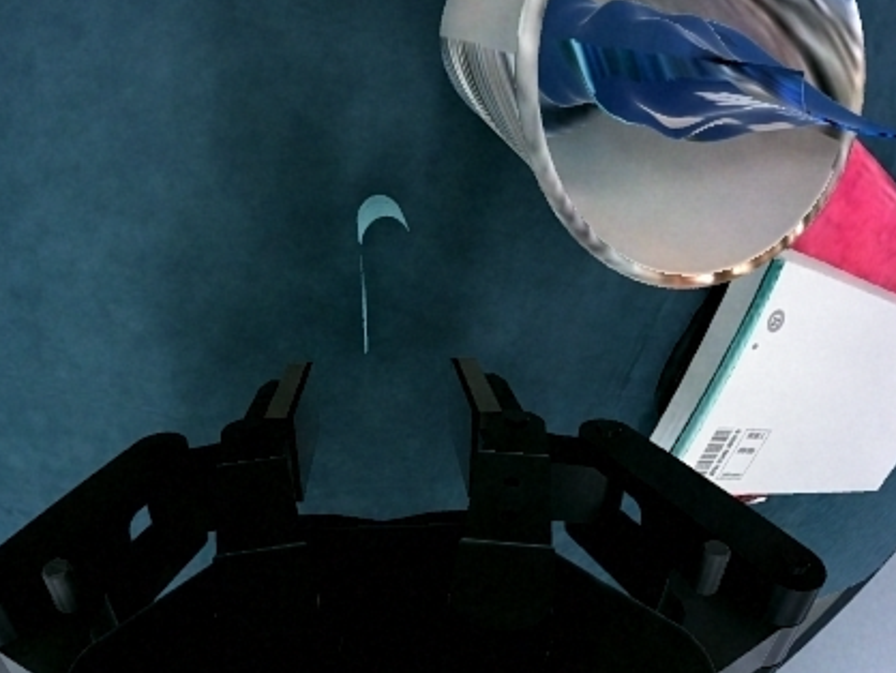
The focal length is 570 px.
Q1. Approach-axis distance from fingertips to the pale blue curved strip at (x=367, y=211), please. I need it in centimetres. A rough figure will do.
A1. 2

Q2. Report fingertip-to-point at (x=691, y=378) range. I need it in centimetres. A rough figure will do.
A2. 13

Q3. Please find the distance between the point at (x=717, y=451) and the gripper's fingertips. I need it in centimetres. A rough figure will do.
A3. 15

Q4. What's the sideways correction so the jaws line up with the point at (x=894, y=395)? I need it in centimetres. A rough figure will do.
A4. 26 right

